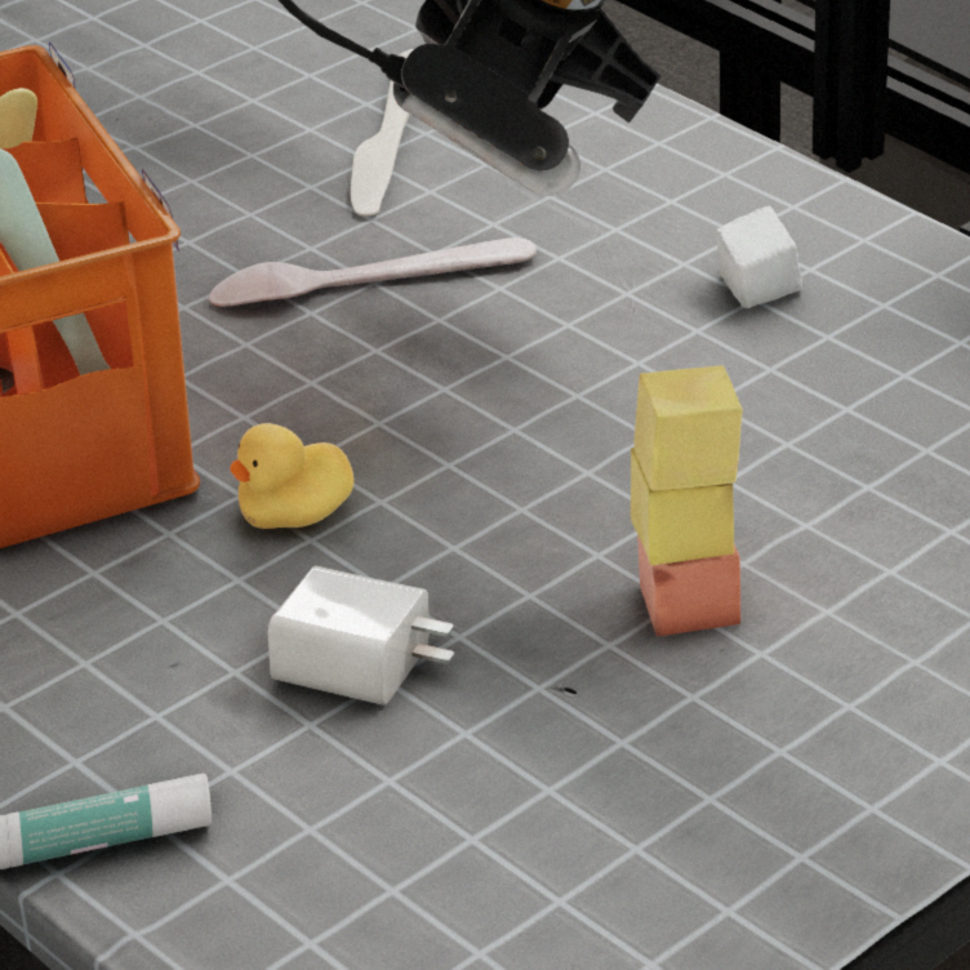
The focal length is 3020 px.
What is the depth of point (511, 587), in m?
1.251
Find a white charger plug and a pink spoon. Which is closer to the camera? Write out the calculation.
White charger plug: pixel (339, 641), depth ≈ 117.8 cm
Pink spoon: pixel (237, 285), depth ≈ 143.4 cm
Compare the depths: 117.8 < 143.4
Closer: white charger plug
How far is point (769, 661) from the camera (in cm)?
120.8
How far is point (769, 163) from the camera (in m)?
1.543
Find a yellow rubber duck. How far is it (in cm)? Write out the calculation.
Location: (315, 490)
Opposite edges: (232, 463), (342, 502)
Apparent span = √((342 - 232)² + (502 - 463)²) = 117 px
Real span ≈ 5.0 cm
Distance from the camera = focal length × real span / apparent span = 3020 × 5.0 / 117 = 129.1 cm
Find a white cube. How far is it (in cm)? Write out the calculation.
Location: (770, 270)
Opposite edges: (743, 216), (772, 300)
Apparent span = √((772 - 743)² + (300 - 216)²) = 89 px
Real span ≈ 4.3 cm
Distance from the camera = focal length × real span / apparent span = 3020 × 4.3 / 89 = 145.9 cm
